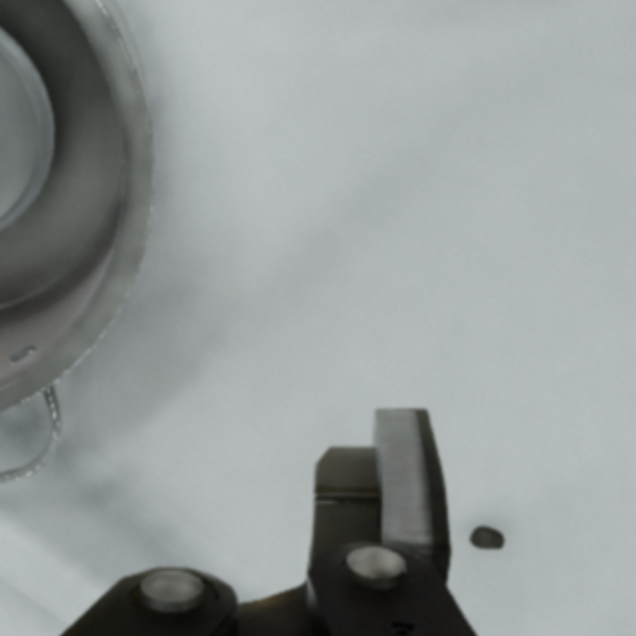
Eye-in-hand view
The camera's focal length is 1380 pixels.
<question>If I'm looking through this camera, how far away is the point at (x=115, y=528) (metres)?</question>
<answer>0.286 m</answer>
<question>Estimate the real-world distance between the point at (x=115, y=528) and the point at (x=365, y=113). In metres, please.</question>
<answer>0.100 m</answer>
<question>What distance is the point at (x=365, y=113) from the camera at (metres)?</question>
<answer>0.262 m</answer>
<question>Which object lies further away from the lens, the point at (x=167, y=84) or the point at (x=397, y=500)?</question>
<answer>The point at (x=167, y=84)</answer>
